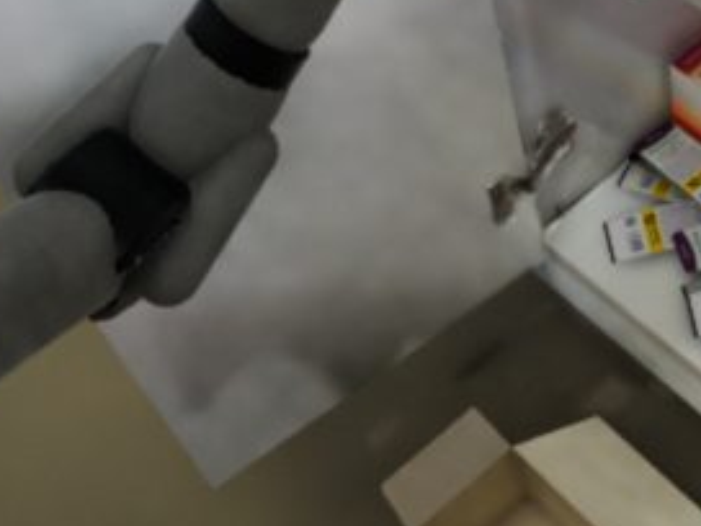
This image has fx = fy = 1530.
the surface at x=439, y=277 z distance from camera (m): 1.2
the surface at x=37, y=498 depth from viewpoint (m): 1.4
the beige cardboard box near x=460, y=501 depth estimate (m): 1.2
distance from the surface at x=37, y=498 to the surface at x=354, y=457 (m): 0.3
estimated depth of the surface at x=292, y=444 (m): 1.3
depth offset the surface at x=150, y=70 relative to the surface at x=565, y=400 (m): -0.5
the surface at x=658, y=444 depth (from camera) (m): 1.3
